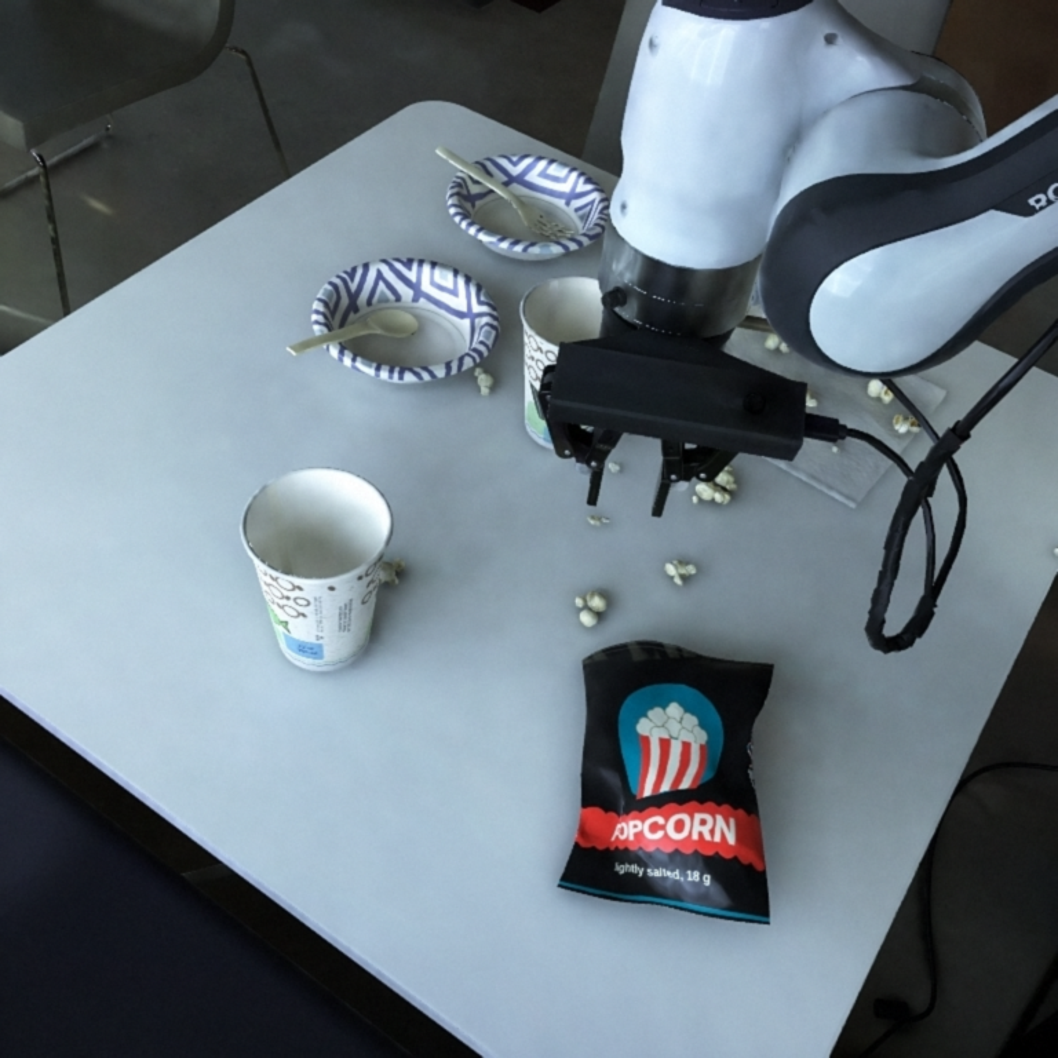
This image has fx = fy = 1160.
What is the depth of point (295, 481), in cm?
71.1
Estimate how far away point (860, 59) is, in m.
0.527
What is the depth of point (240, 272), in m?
1.006
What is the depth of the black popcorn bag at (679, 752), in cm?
73.3
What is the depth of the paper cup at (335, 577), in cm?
75.3
